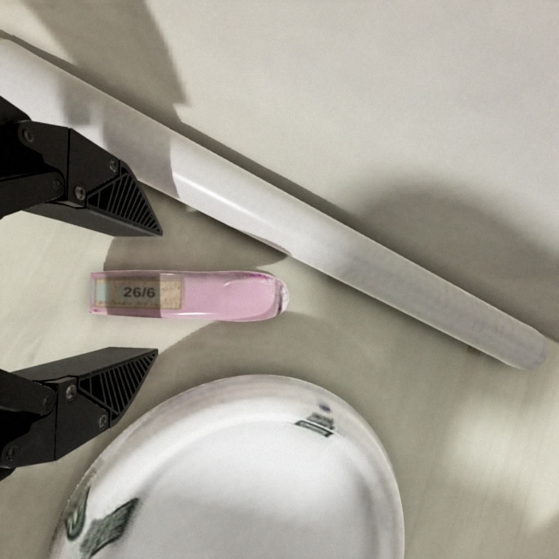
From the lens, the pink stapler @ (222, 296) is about 19.5 centimetres away.
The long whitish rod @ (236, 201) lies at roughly 21.4 centimetres from the camera.
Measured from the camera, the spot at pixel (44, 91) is 18.4 centimetres away.
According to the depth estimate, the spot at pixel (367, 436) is 22.3 centimetres from the camera.
